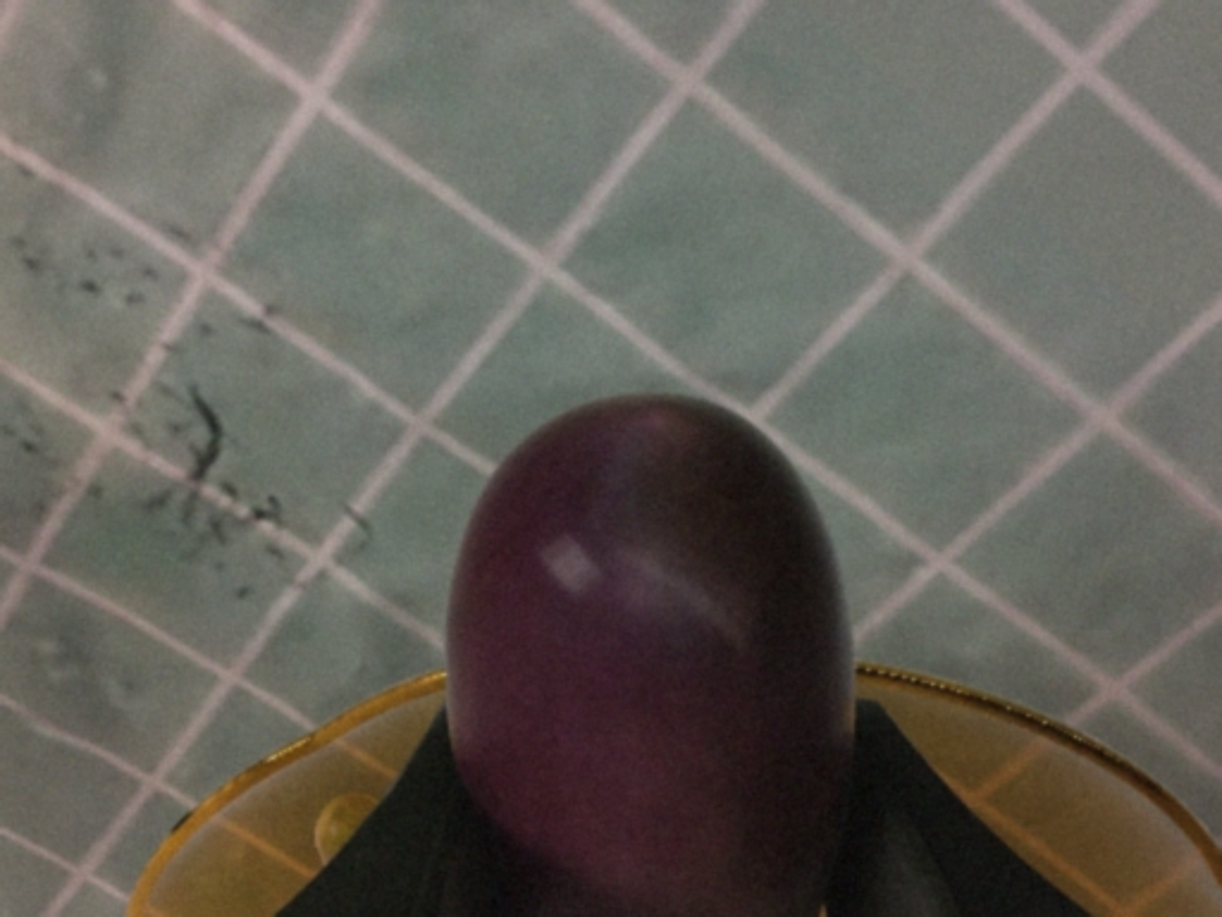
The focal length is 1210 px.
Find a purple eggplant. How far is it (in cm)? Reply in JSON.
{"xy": [638, 533], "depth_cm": 10.5}
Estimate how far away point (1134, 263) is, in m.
0.201
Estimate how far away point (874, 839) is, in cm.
12.6
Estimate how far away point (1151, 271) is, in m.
0.202
